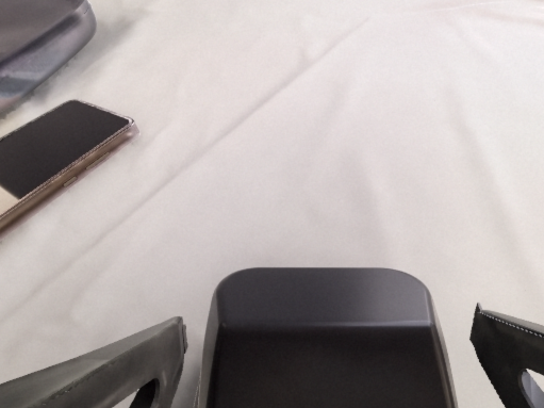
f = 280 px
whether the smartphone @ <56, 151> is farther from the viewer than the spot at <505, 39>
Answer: no
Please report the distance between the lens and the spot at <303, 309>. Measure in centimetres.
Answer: 8.9 cm
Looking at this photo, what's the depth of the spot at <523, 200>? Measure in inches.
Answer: 7.3 in
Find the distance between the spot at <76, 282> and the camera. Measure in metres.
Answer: 0.175 m
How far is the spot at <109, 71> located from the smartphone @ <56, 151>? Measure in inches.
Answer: 6.0 in
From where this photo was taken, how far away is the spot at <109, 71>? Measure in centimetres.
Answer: 34.0 cm
